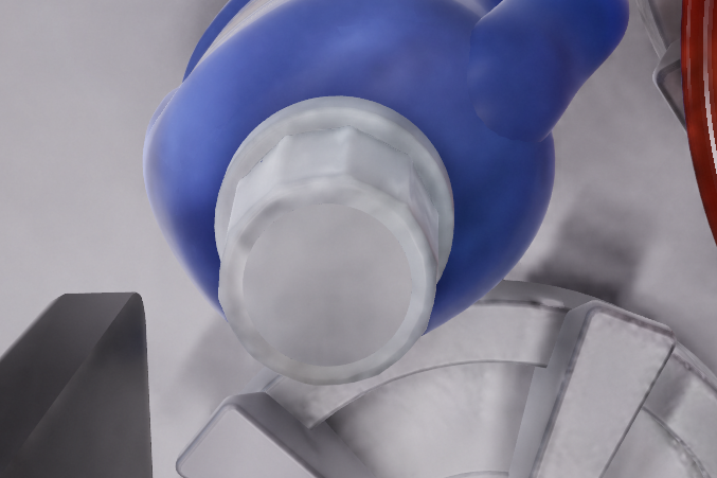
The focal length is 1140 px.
If I wanted my jaws lined up with the point at (205, 335), how far would I slide sideways?

4.6 cm left

In the direction the gripper is pointing, how far off is the point at (595, 129)?

about 14.2 cm

Tell me the sideways distance I'd have to cover to line up with the point at (595, 129).

3.3 cm right

L/R offset to the point at (431, 38) from the tips?

0.1 cm left

